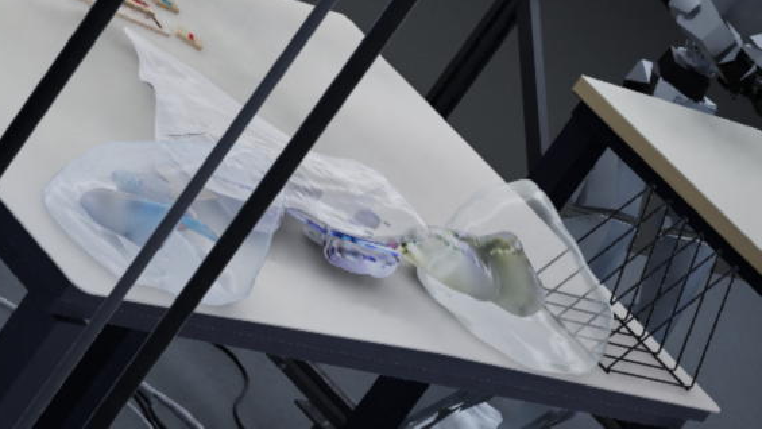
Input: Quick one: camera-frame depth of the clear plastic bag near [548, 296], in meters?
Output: 4.36 meters
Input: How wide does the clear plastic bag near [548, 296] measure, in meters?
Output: 0.23 meters
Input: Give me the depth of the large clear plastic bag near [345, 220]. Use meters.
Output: 4.22 meters
